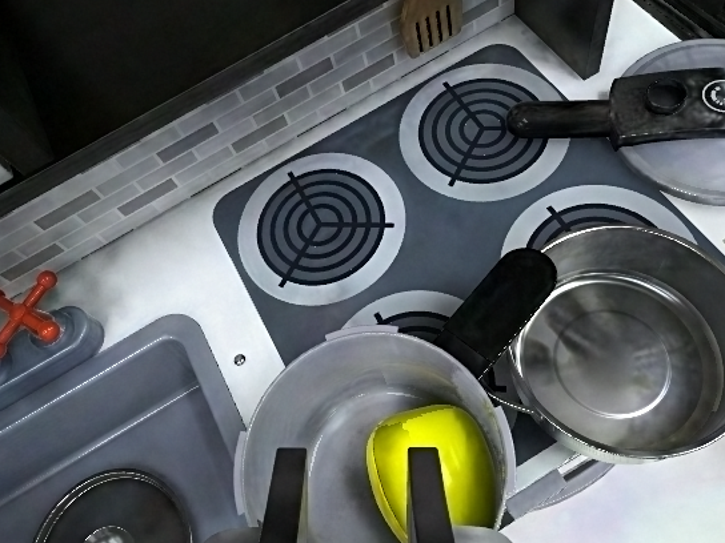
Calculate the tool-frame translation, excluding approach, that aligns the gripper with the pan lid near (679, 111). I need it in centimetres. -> Right: 20.5 centimetres and up: 8.2 centimetres.
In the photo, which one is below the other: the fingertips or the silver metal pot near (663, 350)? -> The fingertips.
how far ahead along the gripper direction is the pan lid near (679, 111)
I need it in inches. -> 10.8 inches.
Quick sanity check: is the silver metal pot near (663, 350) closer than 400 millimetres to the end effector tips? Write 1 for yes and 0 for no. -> 1
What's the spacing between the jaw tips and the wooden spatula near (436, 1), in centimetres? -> 35.4 centimetres.
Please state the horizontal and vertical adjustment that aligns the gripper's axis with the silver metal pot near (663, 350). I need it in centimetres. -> Right: 17.4 centimetres and down: 4.9 centimetres.
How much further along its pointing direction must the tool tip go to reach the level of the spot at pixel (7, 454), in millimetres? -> 261 millimetres.
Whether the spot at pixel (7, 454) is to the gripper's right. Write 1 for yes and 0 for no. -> 0
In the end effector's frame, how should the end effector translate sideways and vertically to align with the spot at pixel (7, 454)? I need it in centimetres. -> Left: 23.3 centimetres and down: 14.6 centimetres.
